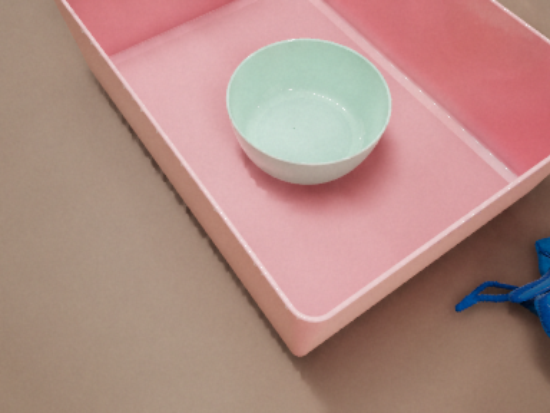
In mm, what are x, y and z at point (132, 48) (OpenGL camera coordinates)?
(-127, 142, -447)

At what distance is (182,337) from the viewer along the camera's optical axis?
0.325 m

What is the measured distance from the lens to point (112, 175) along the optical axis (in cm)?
38.5

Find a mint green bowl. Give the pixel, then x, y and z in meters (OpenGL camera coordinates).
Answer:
(287,121), at (0.010, 0.069, -0.403)

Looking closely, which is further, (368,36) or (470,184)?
(368,36)

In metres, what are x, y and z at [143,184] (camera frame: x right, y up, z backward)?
(-0.100, 0.017, -0.382)

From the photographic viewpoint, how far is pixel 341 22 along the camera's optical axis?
1.545 ft

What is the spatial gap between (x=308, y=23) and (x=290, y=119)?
121 millimetres

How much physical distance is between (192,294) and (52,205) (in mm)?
129

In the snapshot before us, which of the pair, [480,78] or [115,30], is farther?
[115,30]

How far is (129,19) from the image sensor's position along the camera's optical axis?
1.400ft

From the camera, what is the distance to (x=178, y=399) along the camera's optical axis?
30.6 centimetres

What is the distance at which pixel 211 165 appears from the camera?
387mm

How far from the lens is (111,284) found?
34.2 centimetres

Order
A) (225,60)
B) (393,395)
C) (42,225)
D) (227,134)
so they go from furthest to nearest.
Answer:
1. (225,60)
2. (227,134)
3. (42,225)
4. (393,395)

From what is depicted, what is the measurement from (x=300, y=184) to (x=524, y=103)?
0.167 meters

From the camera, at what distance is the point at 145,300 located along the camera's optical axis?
1.105ft

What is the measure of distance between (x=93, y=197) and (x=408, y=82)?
27.8 centimetres
